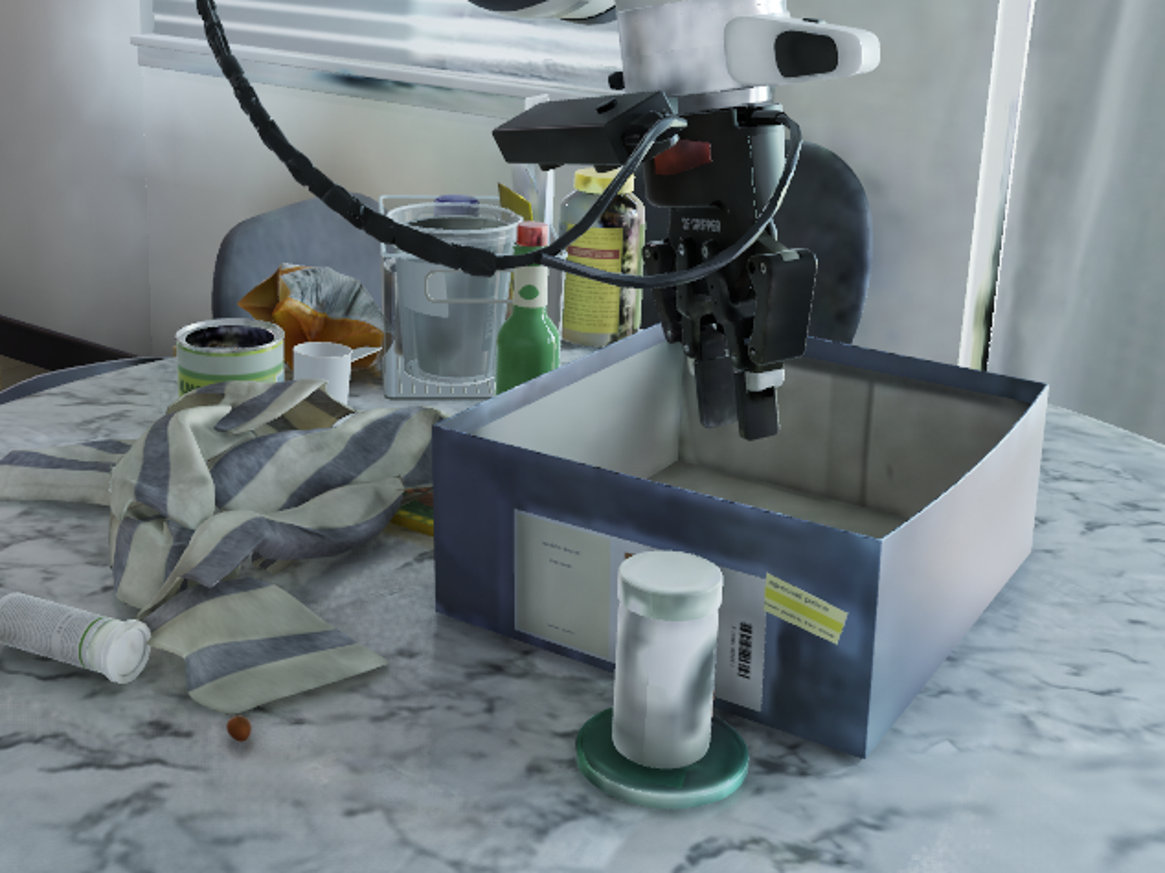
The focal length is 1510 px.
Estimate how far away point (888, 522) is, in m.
1.031
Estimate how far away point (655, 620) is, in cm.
70.4
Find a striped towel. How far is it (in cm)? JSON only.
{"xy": [192, 568], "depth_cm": 83.9}
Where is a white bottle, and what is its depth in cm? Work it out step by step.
Location: (669, 691)
Endpoints: (613, 684), (712, 689)
Span in the image = sqrt((712 - 613)^2 + (689 - 684)^2) = 99 px
Real span ≈ 4.7 cm
Depth = focal length * real span / span in the image = 1510 * 4.7 / 99 = 71.7 cm
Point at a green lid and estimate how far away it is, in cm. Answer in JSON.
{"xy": [704, 783], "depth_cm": 71.5}
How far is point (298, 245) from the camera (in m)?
1.782
